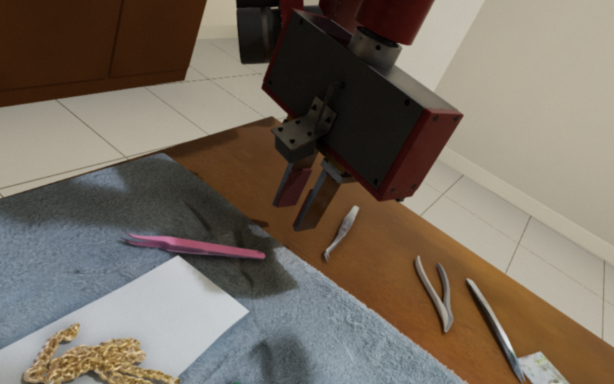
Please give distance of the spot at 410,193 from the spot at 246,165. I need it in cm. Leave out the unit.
23.0
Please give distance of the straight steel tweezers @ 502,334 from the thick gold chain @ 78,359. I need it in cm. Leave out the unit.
36.0
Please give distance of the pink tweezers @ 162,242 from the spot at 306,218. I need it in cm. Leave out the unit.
12.1
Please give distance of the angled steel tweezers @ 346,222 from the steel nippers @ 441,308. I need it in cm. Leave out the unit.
12.8
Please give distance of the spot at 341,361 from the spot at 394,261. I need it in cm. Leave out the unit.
16.5
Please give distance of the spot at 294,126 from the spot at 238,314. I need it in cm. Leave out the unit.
14.4
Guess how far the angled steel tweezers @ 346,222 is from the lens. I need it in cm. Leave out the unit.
50.5
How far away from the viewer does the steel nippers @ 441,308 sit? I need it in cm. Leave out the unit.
44.5
